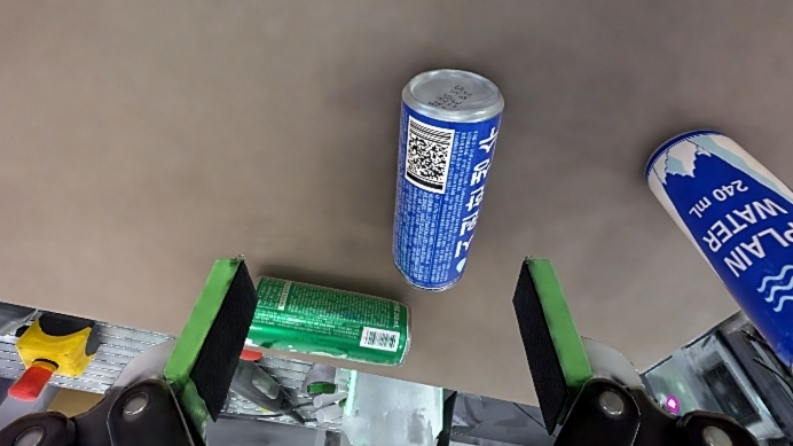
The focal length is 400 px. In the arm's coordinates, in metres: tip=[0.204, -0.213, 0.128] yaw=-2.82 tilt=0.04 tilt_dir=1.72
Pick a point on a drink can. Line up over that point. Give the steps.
Drink can: at (770, 242)
Where the gripper would land: (394, 95)
Offset right in the image ≈ 0.170 m
Offset up in the image ≈ -0.027 m
Image right, in the arm's axes = (cos(yaw), sin(yaw)) = (cos(-2.82), sin(-2.82)) = (-0.949, -0.316)
Image up, in the arm's axes = (-sin(yaw), cos(yaw)) = (0.316, -0.949)
Move = offset right · image right + offset up · image up = 0.170 · (-0.949, -0.316) + (-0.027) · (0.316, -0.949) = (-0.170, -0.028) m
Target = tip + move = (0.204, -0.213) + (-0.170, -0.028) = (0.034, -0.241) m
Length of the move = √((-0.170)² + (-0.028)²) = 0.172 m
Already lined up (within 0.02 m)? 0.172 ≥ 0.02, so no
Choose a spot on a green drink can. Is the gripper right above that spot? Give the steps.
Green drink can: at (373, 329)
Where the gripper would land: (394, 95)
Offset right in the image ≈ -0.018 m
Offset up in the image ≈ -0.181 m
Image right, in the arm's axes = (cos(yaw), sin(yaw)) = (cos(-2.82), sin(-2.82)) = (-0.949, -0.316)
Image up, in the arm's axes = (-sin(yaw), cos(yaw)) = (0.316, -0.949)
Move = offset right · image right + offset up · image up = -0.018 · (-0.949, -0.316) + (-0.181) · (0.316, -0.949) = (-0.040, 0.177) m
Target = tip + move = (0.204, -0.213) + (-0.040, 0.177) = (0.164, -0.036) m
Length of the move = √((-0.040)² + 0.177²) = 0.181 m
Lined up (within 0.02 m)? 0.181 ≥ 0.02, so no
